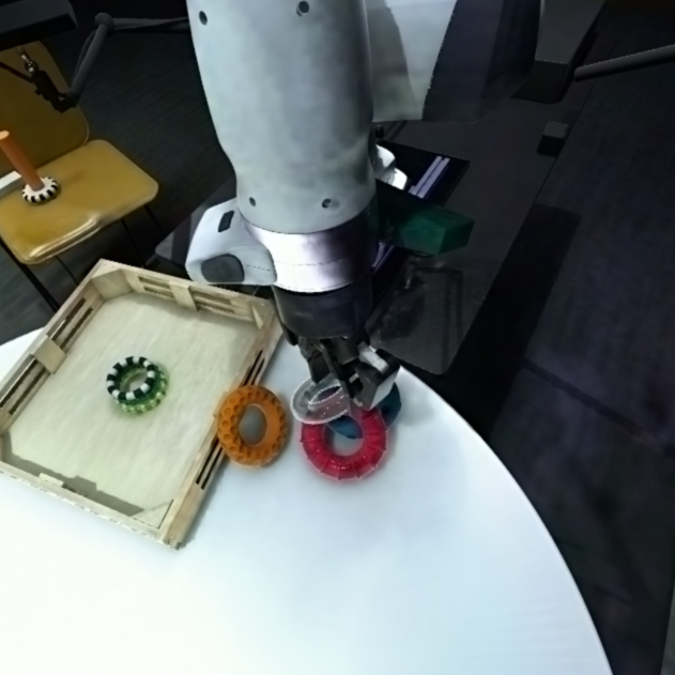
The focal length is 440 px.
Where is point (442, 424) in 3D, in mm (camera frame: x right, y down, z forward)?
(118, 101, 525)

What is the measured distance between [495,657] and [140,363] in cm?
47.7

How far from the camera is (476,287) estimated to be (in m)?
0.77

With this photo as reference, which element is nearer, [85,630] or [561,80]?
[85,630]

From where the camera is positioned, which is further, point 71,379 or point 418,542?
point 71,379

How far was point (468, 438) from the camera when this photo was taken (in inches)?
20.30

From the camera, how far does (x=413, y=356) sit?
693mm

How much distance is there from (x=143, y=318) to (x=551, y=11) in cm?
123.4

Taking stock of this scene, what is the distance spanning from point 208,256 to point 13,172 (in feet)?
4.82

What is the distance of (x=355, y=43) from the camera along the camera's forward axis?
0.668ft

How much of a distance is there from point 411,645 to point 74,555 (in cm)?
34.8

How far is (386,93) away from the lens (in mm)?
274

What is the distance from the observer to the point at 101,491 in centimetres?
47.5

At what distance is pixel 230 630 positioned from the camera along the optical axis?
406 mm

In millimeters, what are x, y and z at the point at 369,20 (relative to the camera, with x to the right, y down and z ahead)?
(16, -173, 250)

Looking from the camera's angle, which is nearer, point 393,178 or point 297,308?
point 297,308

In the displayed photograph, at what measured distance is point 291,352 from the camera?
1.909 ft
